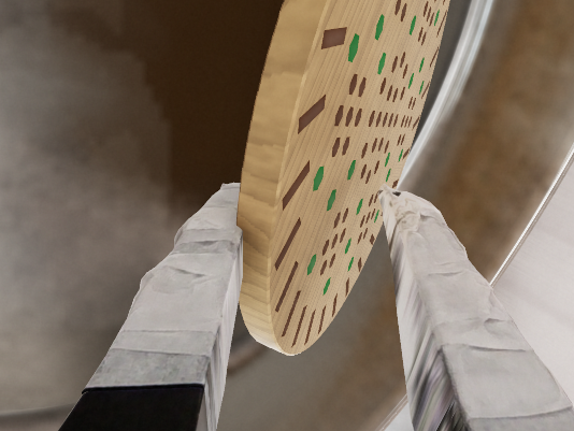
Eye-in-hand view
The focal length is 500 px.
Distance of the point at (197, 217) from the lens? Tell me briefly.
I'd say 107 mm.
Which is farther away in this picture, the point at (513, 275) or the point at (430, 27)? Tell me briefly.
Farther: the point at (513, 275)
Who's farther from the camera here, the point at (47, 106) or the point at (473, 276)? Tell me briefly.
The point at (47, 106) is more distant.
